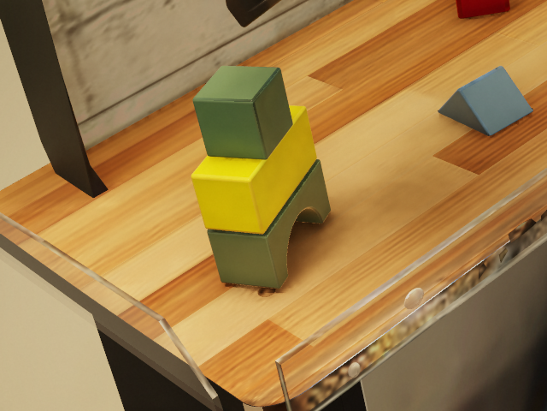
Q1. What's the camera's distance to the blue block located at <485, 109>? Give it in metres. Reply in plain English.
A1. Close to 0.665 m.

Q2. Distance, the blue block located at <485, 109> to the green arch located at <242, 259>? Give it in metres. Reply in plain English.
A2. I get 0.158 m.

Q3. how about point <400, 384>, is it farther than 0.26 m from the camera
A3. Yes.

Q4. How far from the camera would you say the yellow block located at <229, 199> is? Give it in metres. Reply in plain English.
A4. Close to 0.569 m.

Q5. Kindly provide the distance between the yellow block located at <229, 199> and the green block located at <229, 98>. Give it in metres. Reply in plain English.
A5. Straight line: 0.043 m.

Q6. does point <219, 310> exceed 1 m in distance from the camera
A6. No.

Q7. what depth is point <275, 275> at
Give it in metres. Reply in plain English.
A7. About 0.586 m.

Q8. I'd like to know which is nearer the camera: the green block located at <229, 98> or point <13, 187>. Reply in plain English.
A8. The green block located at <229, 98> is in front.

